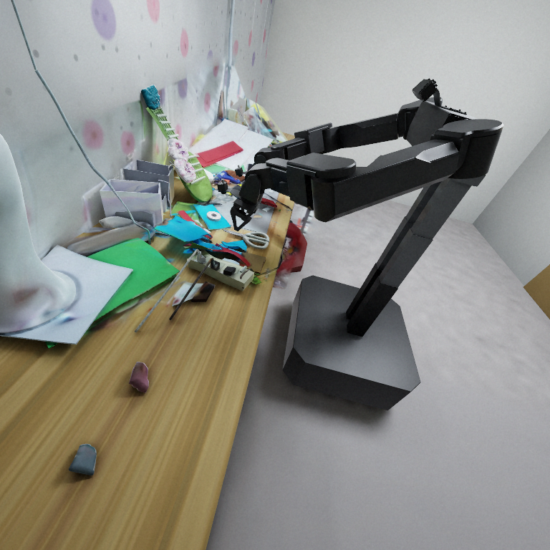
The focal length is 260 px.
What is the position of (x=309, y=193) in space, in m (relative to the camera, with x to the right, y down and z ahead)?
(0.078, -0.183, 0.591)

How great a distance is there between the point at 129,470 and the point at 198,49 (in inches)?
61.26

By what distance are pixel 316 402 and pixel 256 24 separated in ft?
7.973

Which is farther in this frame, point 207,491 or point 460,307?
point 460,307

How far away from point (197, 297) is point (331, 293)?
981 millimetres

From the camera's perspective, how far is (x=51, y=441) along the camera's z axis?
0.429m

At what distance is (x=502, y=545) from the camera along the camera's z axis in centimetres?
103.1

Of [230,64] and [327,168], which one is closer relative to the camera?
[327,168]

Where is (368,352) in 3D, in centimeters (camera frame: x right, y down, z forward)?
(44.7, 37.1, 126.2)

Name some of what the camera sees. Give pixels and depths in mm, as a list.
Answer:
- red sheets (228, 147): 1388 mm
- long grey-brown slab (112, 240): 772 mm
- white board (93, 285): 641 mm
- green sheet (145, 278): 701 mm
- green ukulele shaped craft (187, 175): 938 mm
- grey cord (51, 96): 532 mm

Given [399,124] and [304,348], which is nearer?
[399,124]

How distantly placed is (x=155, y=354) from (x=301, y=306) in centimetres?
91.5

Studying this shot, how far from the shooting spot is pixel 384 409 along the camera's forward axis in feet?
4.220

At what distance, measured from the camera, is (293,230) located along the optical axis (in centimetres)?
211.1

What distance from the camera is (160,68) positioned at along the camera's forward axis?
3.147ft

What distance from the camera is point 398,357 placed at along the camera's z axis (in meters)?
1.279

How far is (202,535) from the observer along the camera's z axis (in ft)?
1.270

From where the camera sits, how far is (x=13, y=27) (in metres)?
0.499
